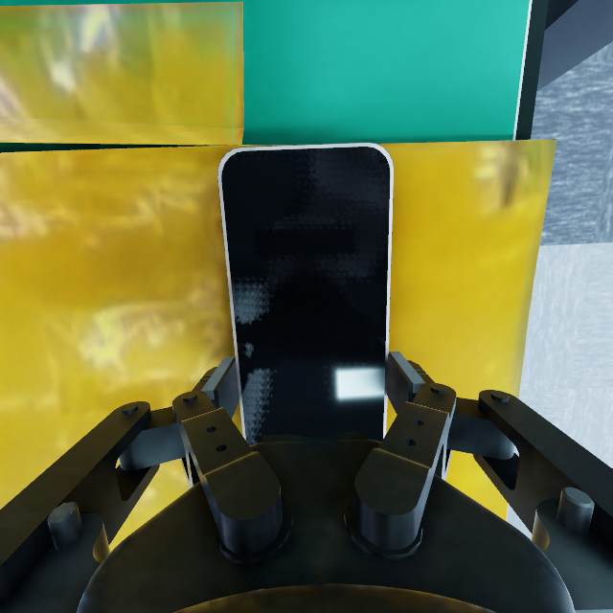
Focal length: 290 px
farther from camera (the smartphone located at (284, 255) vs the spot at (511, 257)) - The spot at (511, 257)
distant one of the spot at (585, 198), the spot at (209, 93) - The spot at (585, 198)
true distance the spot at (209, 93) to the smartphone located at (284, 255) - 9.4 cm
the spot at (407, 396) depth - 11.3 cm
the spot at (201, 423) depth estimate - 8.0 cm
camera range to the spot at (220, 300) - 15.6 cm
